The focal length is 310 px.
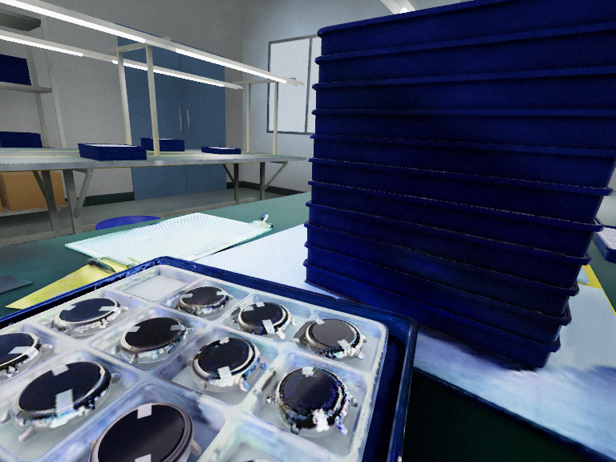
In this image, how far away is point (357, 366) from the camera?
223mm

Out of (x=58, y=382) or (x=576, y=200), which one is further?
(x=576, y=200)

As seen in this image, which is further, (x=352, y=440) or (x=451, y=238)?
(x=451, y=238)

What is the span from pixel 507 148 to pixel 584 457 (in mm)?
232

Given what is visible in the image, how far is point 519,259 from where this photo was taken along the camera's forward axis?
10.70 inches

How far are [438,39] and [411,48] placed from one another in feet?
0.075

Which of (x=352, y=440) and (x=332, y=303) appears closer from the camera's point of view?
(x=352, y=440)

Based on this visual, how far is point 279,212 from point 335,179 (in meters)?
0.485

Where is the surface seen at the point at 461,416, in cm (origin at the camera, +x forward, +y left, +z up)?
(23.8, -11.9, -14.4)

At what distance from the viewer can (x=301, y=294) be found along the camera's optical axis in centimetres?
30.1

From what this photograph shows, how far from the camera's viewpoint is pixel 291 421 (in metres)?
0.166

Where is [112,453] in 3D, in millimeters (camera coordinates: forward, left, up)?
(140, 89, -102)

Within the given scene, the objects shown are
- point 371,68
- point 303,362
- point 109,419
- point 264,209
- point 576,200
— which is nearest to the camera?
point 109,419

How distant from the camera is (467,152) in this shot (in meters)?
0.279

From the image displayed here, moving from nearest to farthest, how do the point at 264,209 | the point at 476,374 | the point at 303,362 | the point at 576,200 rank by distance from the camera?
the point at 303,362 < the point at 576,200 < the point at 476,374 < the point at 264,209

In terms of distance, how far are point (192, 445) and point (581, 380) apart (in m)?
0.324

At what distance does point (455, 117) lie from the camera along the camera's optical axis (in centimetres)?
27.9

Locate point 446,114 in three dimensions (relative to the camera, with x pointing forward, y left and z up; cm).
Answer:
(27.8, -12.6, 10.6)

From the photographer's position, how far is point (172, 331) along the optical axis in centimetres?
22.8

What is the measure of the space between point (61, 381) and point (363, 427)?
17.4 cm

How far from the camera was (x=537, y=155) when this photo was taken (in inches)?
9.85

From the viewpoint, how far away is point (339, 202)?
14.57 inches

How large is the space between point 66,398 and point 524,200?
35.2 centimetres
